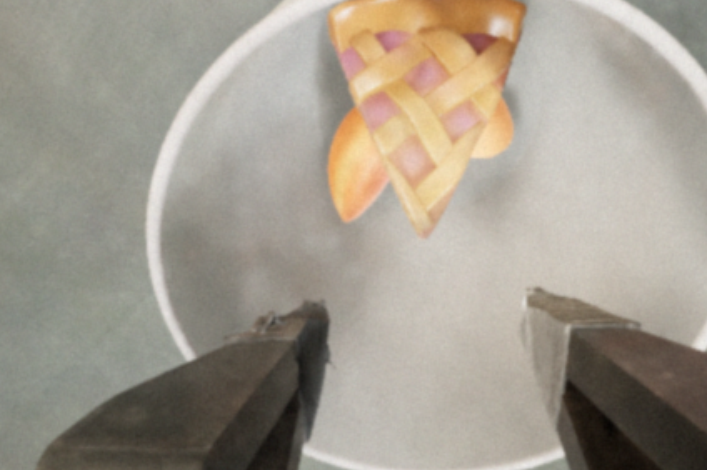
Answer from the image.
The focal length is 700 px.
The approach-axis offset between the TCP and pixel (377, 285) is seventy-six millimetres.
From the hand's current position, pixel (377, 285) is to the left.
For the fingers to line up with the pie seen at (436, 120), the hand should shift six millimetres right.
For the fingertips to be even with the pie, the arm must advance sixty-seven millimetres.
